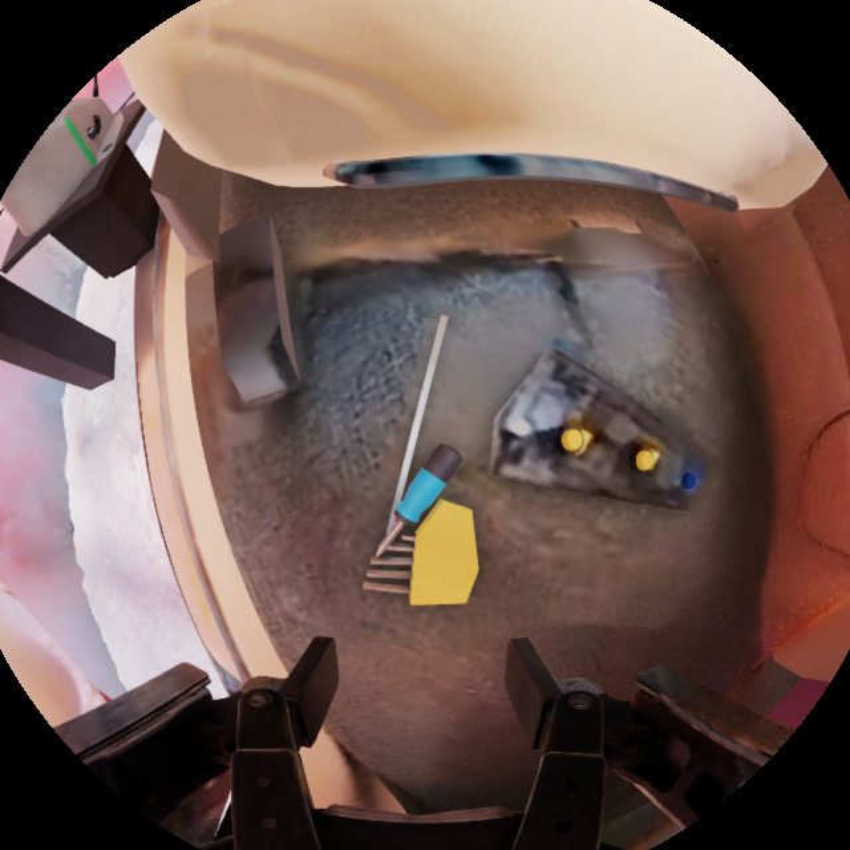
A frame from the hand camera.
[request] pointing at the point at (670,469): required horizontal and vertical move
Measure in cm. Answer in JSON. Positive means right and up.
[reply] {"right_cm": 20.0, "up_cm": 6.2}
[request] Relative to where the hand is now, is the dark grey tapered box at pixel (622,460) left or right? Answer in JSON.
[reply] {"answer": "right"}
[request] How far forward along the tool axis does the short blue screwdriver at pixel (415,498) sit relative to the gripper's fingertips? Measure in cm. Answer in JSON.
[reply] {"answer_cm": 10.5}
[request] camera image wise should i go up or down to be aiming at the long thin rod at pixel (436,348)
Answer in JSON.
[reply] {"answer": "up"}
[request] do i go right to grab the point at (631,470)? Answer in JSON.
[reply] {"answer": true}
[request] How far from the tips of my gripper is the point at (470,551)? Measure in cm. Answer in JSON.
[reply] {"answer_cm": 11.4}
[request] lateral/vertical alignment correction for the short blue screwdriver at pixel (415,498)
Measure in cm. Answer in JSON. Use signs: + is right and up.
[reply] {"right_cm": -0.5, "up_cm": 5.0}
